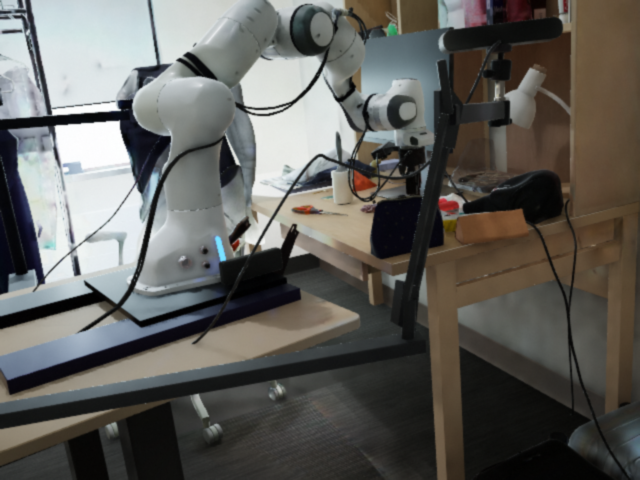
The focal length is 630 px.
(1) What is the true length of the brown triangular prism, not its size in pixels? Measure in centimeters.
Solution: about 17 centimetres
